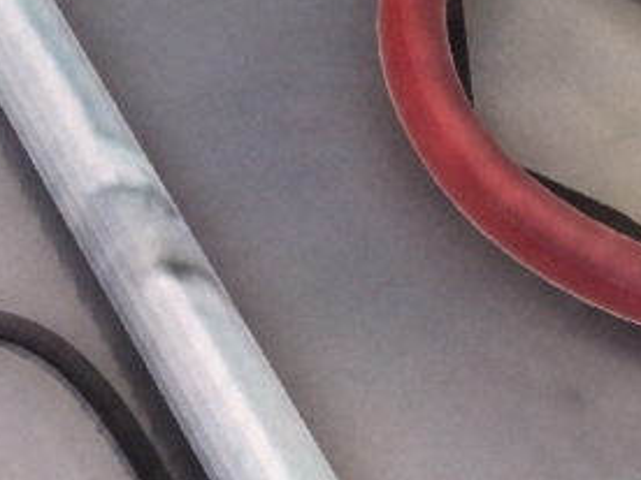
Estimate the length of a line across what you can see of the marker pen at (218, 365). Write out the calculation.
Real span ≈ 1.2 cm
Opposite edges: (165, 396), (257, 344)
Apparent span = √((257 − 165)² + (396 − 344)²) = 106 px
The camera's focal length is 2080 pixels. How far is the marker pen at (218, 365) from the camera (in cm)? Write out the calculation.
Depth = focal length × real span ÷ apparent span = 2080 × 1.2 ÷ 106 = 23.5 cm
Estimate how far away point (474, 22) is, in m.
0.264
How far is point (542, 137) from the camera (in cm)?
25.4
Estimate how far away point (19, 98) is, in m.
0.245
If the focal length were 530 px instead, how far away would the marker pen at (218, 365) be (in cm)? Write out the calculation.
Depth = focal length × real span ÷ apparent span = 530 × 1.2 ÷ 106 = 6.0 cm
